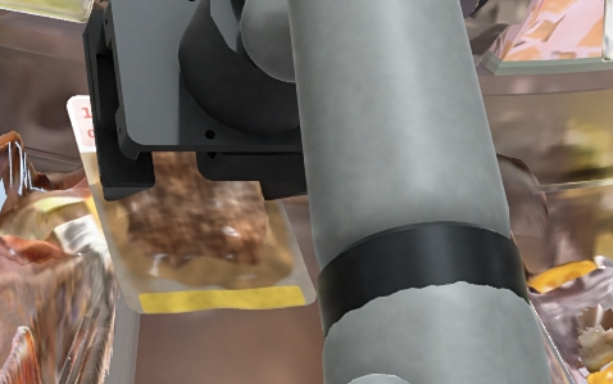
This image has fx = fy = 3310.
Of the surface at column 550, row 308 and the surface at column 277, row 116, which lies nearer to the camera?
(A) the surface at column 277, row 116
(B) the surface at column 550, row 308
Answer:
A
Distance of the surface at column 417, row 320 from the lens?
(A) 38.6 in
(B) 70.9 in
Answer:
A
How much distance lies between the surface at column 330, row 316 and the surface at column 33, row 317, point to point?
(A) 16.7 in
(B) 32.1 in
(C) 8.7 in
(D) 61.6 in
Answer:
A
Which is the closer of the two, the surface at column 609, row 265 or the surface at column 335, row 63?
(A) the surface at column 335, row 63
(B) the surface at column 609, row 265
Answer:
A
From the camera's point of view, is the surface at column 33, row 317 more than 90 in away?
(A) Yes
(B) No
Answer:
B
Camera distance of the surface at column 330, row 316?
(A) 20.4 in
(B) 10.5 in
(C) 5.4 in
(D) 39.6 in
Answer:
D
